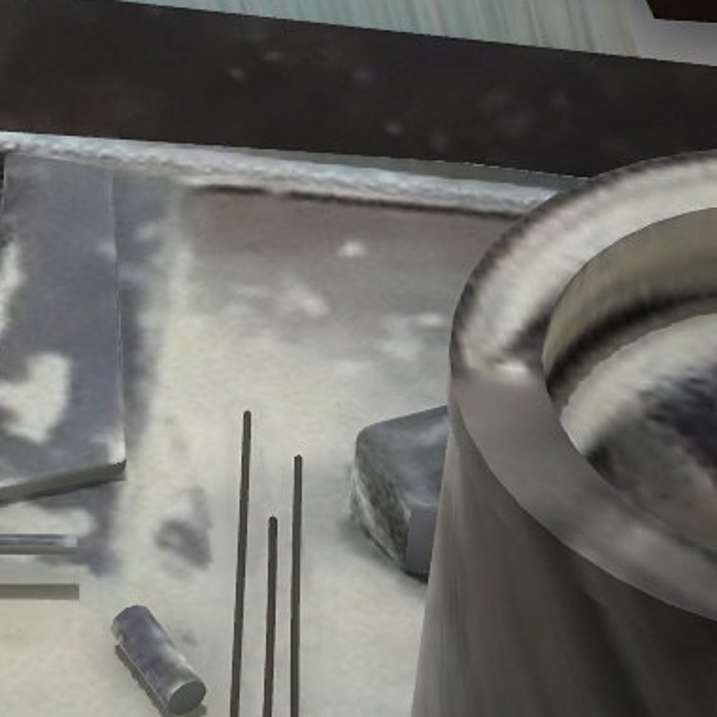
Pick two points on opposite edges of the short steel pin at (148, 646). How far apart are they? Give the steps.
True size ≈ 2.2 cm
Edges: (122, 611), (194, 707)
Apparent size = √((194 − 122)² + (707 − 611)²) = 120 px
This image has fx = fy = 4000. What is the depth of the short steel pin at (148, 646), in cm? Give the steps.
Depth = focal length × true size / apparent size = 4000 × 2.2 / 120 = 73.3 cm
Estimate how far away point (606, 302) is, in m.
0.609
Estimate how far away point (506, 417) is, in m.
0.570
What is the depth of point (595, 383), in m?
0.604
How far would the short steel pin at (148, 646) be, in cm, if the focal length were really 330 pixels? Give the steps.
Depth = focal length × true size / apparent size = 330 × 2.2 / 120 = 6.1 cm
